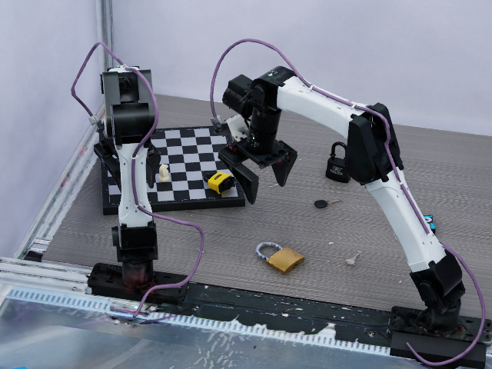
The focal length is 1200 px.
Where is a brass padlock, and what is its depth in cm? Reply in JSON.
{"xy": [284, 261], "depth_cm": 250.6}
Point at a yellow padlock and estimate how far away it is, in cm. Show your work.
Location: (216, 181)
Edges: (212, 189), (223, 173)
Apparent size = sqrt((223 - 212)**2 + (189 - 173)**2) = 19 px
Actual size ~ 4.6 cm
Depth = focal length * actual size / apparent size = 1200 * 4.6 / 19 = 290.5 cm
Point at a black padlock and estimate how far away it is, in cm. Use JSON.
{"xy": [336, 170], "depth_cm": 275.7}
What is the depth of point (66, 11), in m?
2.761
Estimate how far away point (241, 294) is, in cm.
244.5
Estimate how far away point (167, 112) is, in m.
3.005
